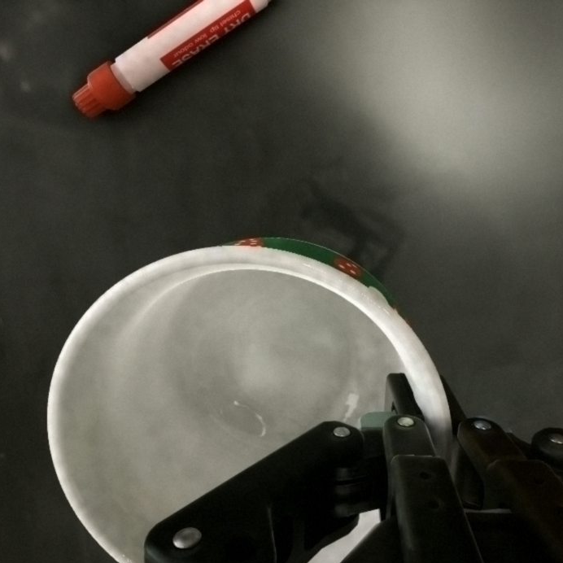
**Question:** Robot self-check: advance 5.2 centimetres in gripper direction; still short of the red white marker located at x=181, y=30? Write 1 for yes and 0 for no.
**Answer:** 1

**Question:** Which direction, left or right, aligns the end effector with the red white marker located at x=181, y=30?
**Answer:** Left

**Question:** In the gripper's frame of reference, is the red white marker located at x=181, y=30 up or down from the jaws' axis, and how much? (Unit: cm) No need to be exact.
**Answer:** 15 centimetres up

